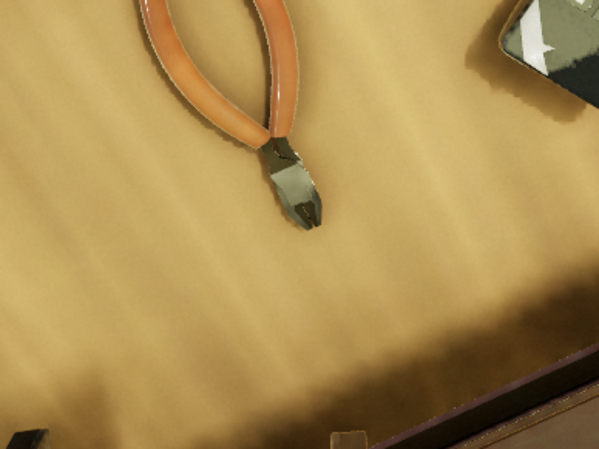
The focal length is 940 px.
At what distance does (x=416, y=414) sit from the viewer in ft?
1.43

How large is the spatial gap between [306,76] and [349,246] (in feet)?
0.25

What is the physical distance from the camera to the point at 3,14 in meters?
0.34

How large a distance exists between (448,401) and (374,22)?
18.2 cm

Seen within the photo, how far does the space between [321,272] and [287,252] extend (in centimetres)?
1.8

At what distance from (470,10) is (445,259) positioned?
0.351ft

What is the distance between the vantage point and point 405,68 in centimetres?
36.2

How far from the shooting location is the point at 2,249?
37.7 cm

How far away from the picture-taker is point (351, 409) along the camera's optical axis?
0.43m

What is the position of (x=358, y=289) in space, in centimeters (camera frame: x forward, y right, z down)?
(40.4, 2.5, 2.7)

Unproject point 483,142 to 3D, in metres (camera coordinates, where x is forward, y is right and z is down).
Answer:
(0.379, 0.074, -0.033)

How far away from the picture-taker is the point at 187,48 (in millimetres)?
348

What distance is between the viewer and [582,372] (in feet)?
0.99

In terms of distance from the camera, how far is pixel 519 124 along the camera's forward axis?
0.38m

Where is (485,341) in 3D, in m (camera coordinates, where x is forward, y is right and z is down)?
(0.423, 0.082, 0.052)

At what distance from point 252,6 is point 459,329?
0.17 m

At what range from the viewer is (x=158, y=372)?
41.2cm
